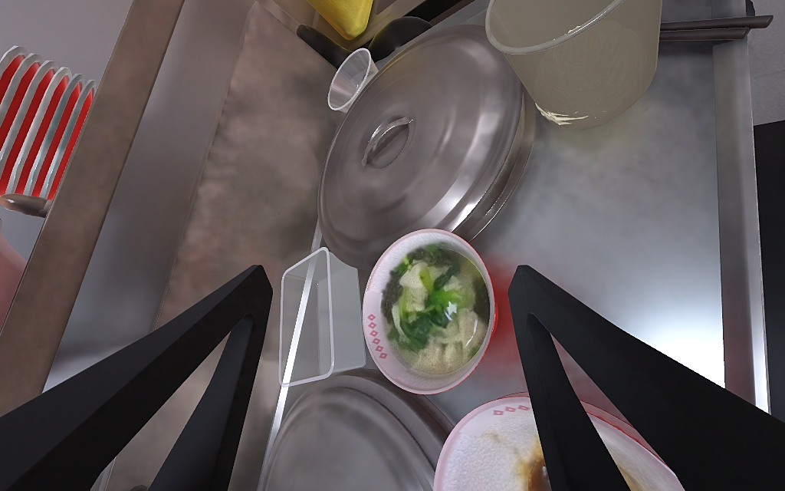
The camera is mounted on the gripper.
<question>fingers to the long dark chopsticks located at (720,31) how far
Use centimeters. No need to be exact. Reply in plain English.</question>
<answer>The gap from the gripper tips to the long dark chopsticks located at (720,31) is around 41 centimeters.</answer>
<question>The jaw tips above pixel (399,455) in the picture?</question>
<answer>Yes.</answer>
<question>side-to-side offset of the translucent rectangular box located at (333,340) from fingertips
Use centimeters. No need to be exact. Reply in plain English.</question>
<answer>The horizontal offset in the image from the tool tip to the translucent rectangular box is 9 centimeters left.</answer>
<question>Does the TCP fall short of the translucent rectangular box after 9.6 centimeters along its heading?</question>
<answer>yes</answer>
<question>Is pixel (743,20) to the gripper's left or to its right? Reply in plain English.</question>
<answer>To bring the tool in line with pixel (743,20), nudge it right.</answer>
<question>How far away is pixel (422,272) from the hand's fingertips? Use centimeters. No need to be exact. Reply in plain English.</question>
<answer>The distance separating pixel (422,272) from the fingertips is 27 centimeters.</answer>
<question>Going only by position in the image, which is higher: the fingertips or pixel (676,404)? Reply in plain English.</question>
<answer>The fingertips are higher in the image.</answer>
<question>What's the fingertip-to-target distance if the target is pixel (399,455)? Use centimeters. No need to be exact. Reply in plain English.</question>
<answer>The Euclidean distance from the gripper fingertips to pixel (399,455) is 34 centimeters.</answer>
